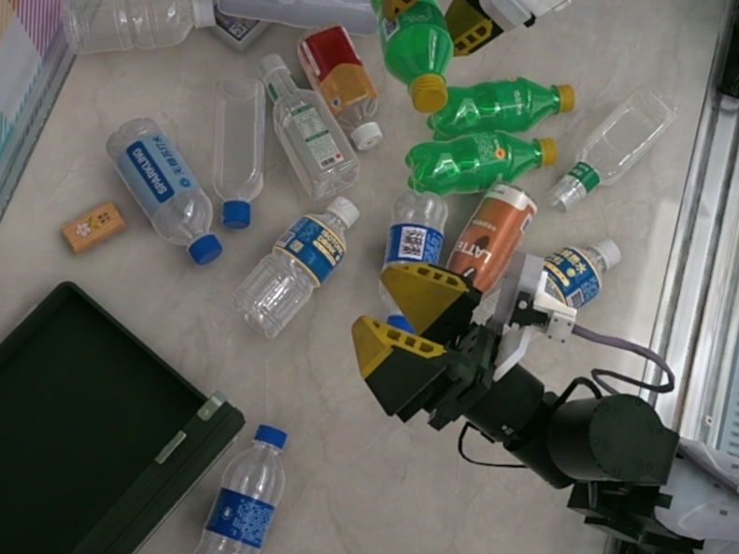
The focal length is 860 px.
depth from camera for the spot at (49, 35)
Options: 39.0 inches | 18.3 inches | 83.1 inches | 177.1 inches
39.0 inches
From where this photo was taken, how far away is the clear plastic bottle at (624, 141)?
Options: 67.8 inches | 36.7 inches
36.7 inches
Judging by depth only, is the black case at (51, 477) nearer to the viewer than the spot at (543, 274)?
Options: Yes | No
No
